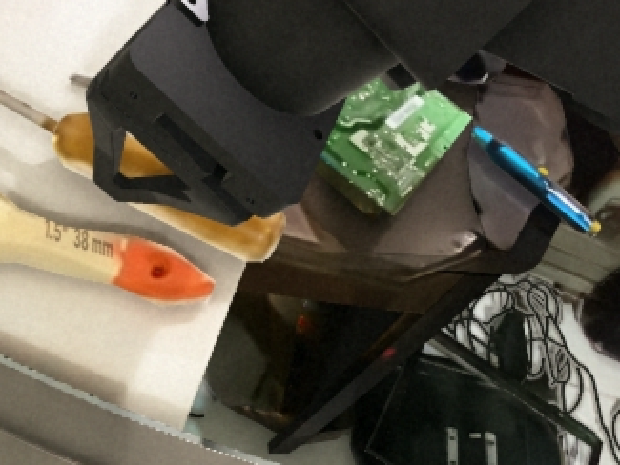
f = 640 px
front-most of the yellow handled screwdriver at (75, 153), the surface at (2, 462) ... The surface at (2, 462).
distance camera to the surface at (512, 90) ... 61.3 centimetres.
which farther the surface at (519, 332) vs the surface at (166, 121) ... The surface at (519, 332).
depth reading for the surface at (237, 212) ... 20.3 centimetres.
